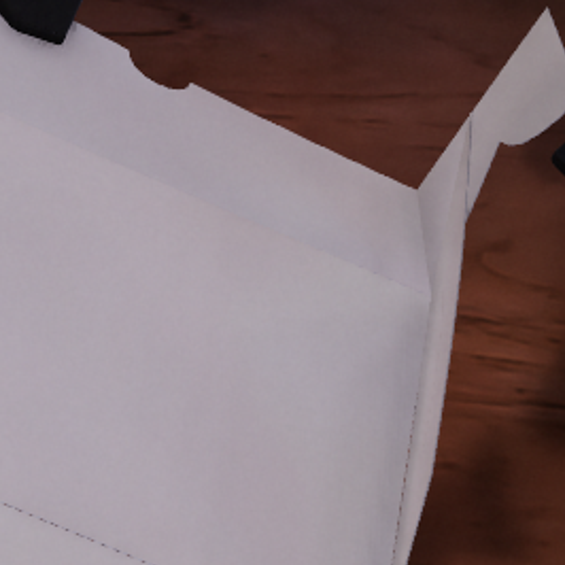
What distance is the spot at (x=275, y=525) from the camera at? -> 25.4 inches
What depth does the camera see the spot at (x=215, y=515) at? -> 25.2 inches
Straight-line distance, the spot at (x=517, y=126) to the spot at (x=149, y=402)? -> 5.4 inches
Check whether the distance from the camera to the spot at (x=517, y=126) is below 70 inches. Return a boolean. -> True
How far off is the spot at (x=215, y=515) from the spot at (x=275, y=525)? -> 0.6 inches
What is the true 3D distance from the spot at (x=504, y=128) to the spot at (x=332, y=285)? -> 2.7 inches
